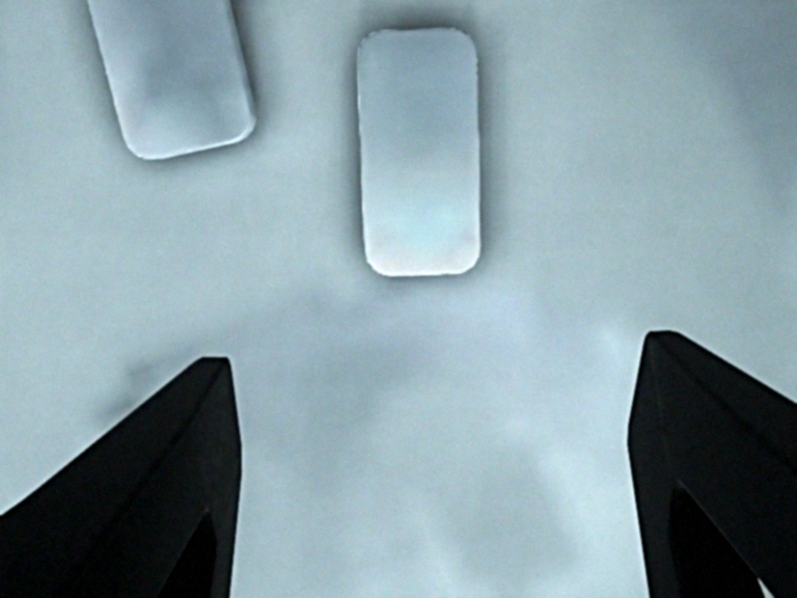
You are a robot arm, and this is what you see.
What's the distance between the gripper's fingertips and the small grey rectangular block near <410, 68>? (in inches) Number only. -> 2.4
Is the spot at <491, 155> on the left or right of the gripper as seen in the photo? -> right
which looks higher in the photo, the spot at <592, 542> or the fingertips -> the fingertips
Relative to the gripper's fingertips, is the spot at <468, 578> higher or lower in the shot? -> lower
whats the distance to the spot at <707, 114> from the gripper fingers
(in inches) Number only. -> 3.0
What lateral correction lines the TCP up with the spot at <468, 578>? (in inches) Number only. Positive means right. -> +0.3
